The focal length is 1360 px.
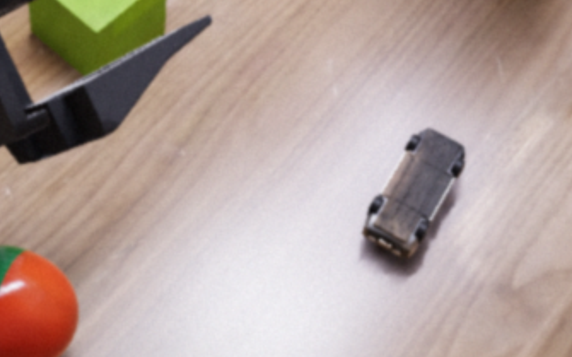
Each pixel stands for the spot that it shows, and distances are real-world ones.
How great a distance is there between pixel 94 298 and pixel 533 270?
22.6 centimetres

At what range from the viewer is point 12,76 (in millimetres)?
511

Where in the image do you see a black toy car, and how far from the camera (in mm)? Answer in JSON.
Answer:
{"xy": [417, 178], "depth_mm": 705}

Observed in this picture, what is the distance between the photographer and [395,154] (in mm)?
738

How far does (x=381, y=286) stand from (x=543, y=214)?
0.10 meters

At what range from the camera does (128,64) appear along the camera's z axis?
0.49m

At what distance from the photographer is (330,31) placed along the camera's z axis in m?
0.77

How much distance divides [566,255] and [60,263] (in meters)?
0.26

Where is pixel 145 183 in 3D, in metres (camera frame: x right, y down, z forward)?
(-0.073, 0.003, 0.715)

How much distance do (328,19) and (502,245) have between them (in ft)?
0.54

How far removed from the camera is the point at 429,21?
78.4cm

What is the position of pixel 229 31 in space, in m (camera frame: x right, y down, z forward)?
(-0.032, -0.083, 0.767)

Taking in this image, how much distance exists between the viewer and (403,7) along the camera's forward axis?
78.7cm

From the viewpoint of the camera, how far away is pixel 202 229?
70.5 cm

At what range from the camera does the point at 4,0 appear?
0.40 m
